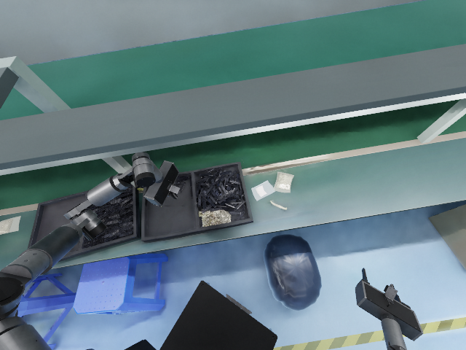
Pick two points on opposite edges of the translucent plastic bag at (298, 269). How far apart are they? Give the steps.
True size ≈ 32.4 cm
Opposite edges: (268, 278), (317, 264)
Size in the image = √((317 − 268)² + (278 − 264)²) = 51 px
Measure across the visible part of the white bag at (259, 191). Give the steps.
True size ≈ 9.8 cm
Opposite edges: (253, 195), (271, 186)
Size in the image = √((271 − 253)² + (195 − 186)²) = 20 px
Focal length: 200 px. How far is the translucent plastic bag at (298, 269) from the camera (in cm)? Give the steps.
Distance from the camera = focal length × true size / size in the image = 200 × 32.4 / 51 = 127.1 cm
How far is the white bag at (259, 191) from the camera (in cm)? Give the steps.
Distance from the camera = focal length × true size / size in the image = 200 × 9.8 / 20 = 98.0 cm
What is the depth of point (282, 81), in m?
0.34
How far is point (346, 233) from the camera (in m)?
1.55
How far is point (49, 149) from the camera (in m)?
0.30
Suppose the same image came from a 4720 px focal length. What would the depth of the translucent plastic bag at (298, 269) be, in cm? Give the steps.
Distance from the camera = focal length × true size / size in the image = 4720 × 32.4 / 51 = 2998.6 cm
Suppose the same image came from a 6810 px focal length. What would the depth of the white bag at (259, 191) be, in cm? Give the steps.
Distance from the camera = focal length × true size / size in the image = 6810 × 9.8 / 20 = 3336.9 cm
